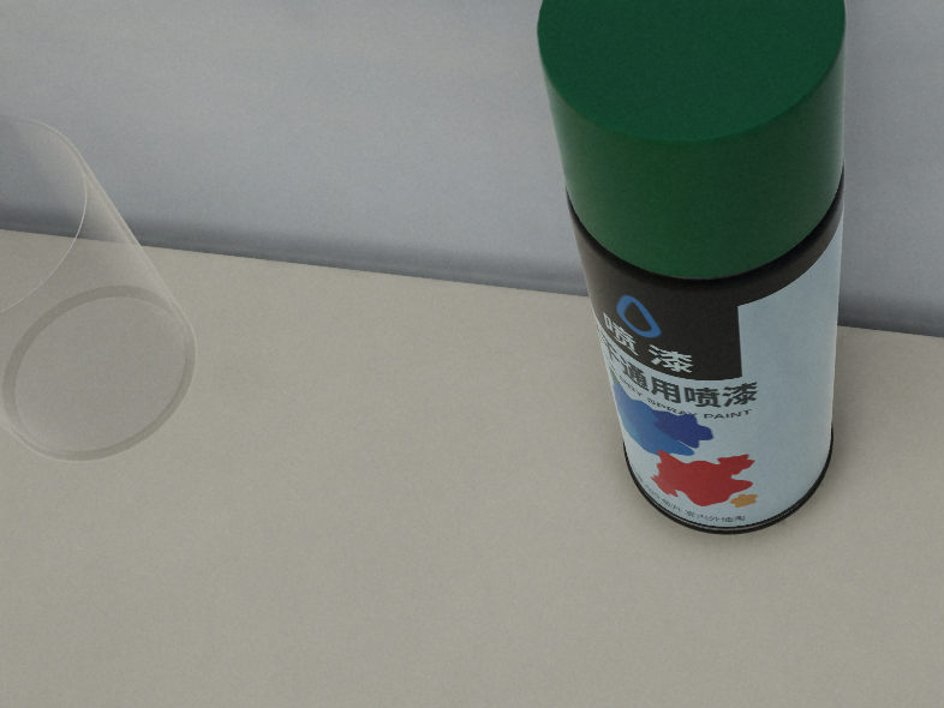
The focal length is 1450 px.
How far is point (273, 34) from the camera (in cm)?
41.1
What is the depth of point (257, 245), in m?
0.525
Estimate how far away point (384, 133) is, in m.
0.445
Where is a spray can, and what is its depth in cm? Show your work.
Position in the image: (736, 460)
Edges: (605, 361), (835, 340)
Size in pixels = sqrt((835 - 605)**2 + (361 - 340)**2) = 231 px
Real size ~ 6.0 cm
Depth = focal length * real size / size in pixels = 1450 * 6.0 / 231 = 37.7 cm
